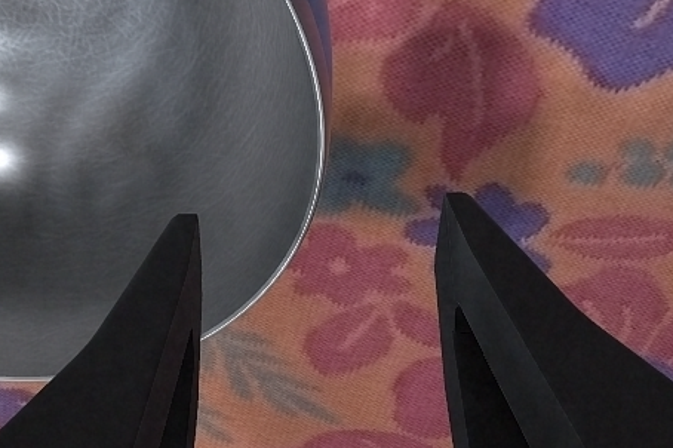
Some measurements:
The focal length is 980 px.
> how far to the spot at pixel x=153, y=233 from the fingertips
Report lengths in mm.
66 millimetres
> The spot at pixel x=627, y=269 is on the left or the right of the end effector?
right
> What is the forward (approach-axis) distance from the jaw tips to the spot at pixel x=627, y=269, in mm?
72 millimetres
